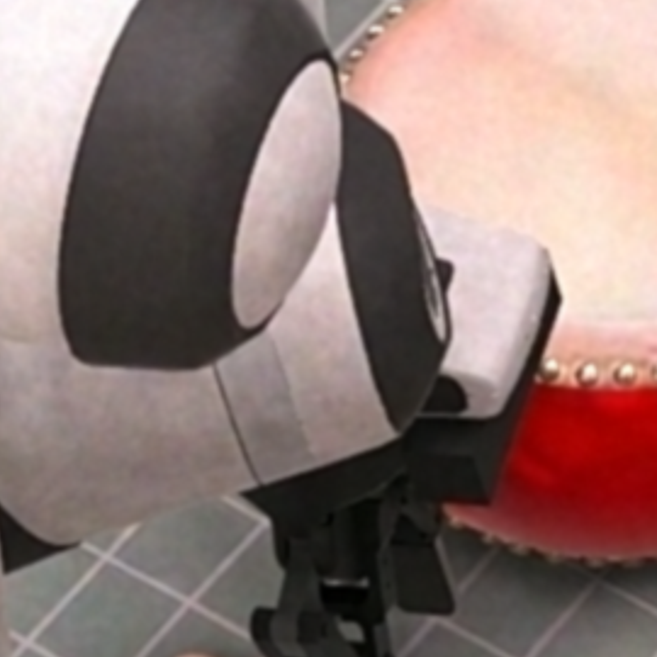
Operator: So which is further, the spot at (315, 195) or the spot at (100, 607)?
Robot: spot at (100, 607)
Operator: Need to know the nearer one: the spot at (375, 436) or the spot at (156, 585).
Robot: spot at (375, 436)
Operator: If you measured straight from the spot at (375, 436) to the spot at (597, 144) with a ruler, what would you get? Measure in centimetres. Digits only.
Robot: 33
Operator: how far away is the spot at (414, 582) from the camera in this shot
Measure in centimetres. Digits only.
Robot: 214
